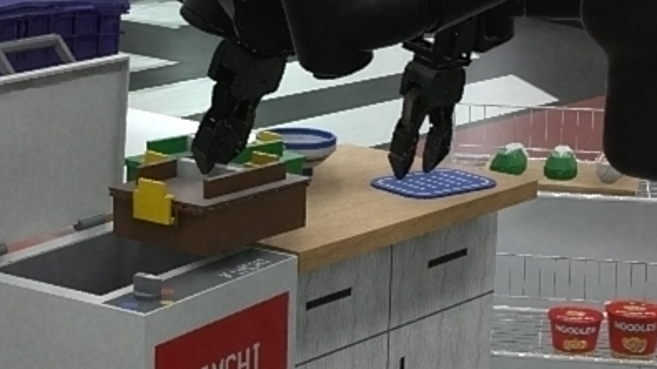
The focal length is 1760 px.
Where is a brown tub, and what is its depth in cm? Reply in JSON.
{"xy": [155, 225], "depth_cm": 209.7}
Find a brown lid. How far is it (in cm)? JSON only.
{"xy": [200, 196], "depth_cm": 208.1}
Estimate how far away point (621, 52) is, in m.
1.97
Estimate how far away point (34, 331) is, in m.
2.02
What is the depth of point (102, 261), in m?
2.27
